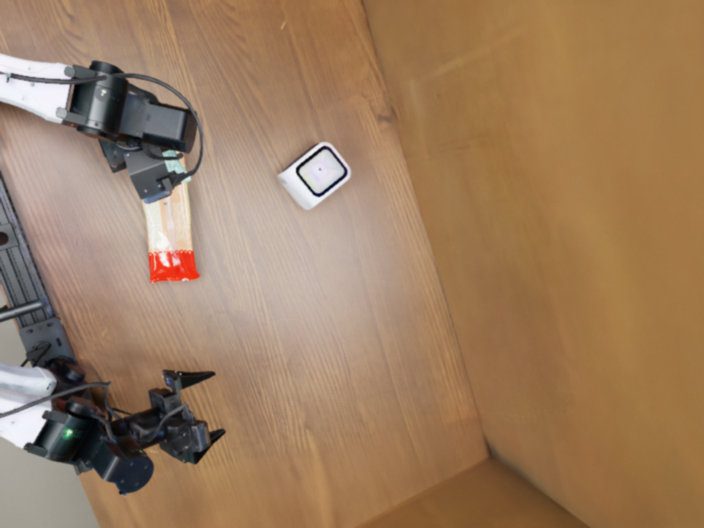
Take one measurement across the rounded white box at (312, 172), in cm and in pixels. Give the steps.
Real span ≈ 9.3 cm
Edge pixels: (300, 156), (330, 194)
Span in the image = sqrt((330 - 300)^2 + (194 - 156)^2) = 48 px
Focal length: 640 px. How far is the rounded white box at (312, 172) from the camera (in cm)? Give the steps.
Depth = focal length * real span / span in the image = 640 * 9.3 / 48 = 124.0 cm
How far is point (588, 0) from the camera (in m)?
0.699
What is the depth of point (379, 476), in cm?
138.7
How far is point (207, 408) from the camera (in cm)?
126.3
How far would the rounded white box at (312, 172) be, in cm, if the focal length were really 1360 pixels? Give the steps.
Depth = focal length * real span / span in the image = 1360 * 9.3 / 48 = 263.5 cm
